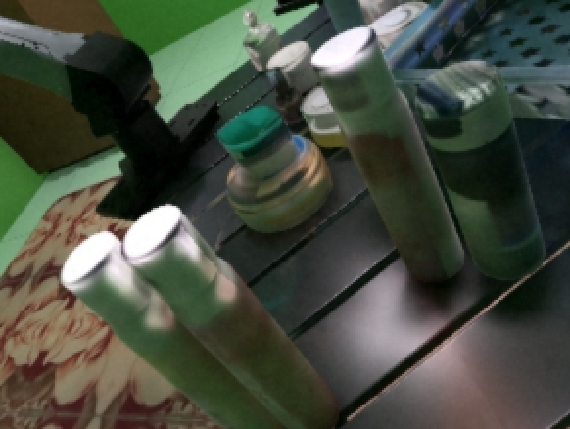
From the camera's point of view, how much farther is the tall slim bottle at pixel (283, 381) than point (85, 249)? Estimated 35mm.
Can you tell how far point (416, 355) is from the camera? 268mm from the camera.
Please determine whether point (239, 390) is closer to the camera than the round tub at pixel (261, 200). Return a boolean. true
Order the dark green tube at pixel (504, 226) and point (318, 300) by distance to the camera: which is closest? Should be the dark green tube at pixel (504, 226).
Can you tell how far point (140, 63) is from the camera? Estimated at 485mm.
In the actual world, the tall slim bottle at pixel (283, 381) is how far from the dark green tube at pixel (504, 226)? Roughly 128mm in a straight line.
